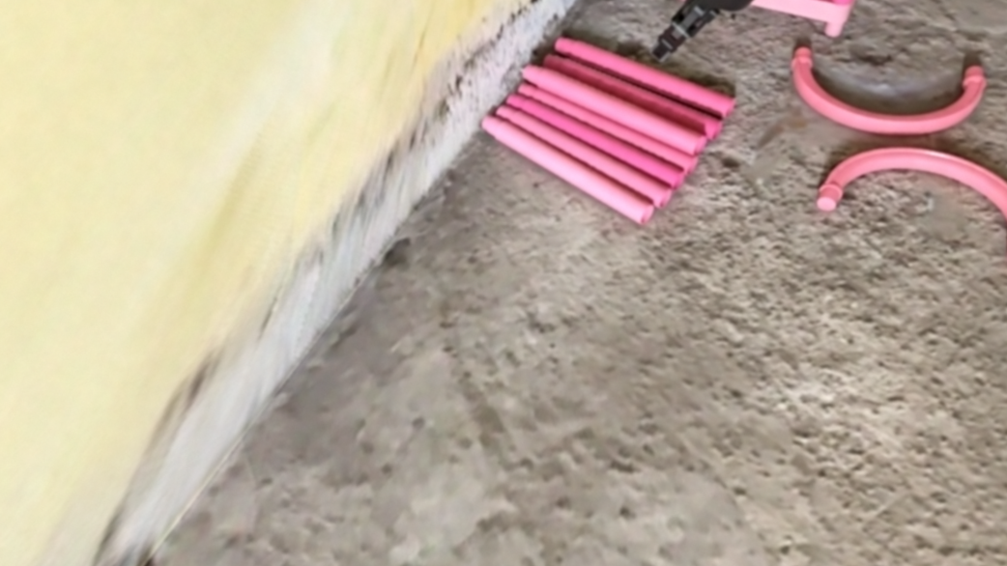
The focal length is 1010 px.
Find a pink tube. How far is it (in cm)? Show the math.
Pixel: (676, 89)
Edges: (556, 43), (732, 109)
Apparent size = √((732 - 556)² + (109 - 43)²) = 188 px
True size ≈ 24.9 cm
Distance = focal length × true size / apparent size = 1010 × 24.9 / 188 = 133.8 cm
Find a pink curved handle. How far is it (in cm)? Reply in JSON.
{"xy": [973, 77], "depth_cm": 122.3}
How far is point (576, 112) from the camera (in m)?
1.26
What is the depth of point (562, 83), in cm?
126.8
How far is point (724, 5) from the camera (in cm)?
110.8
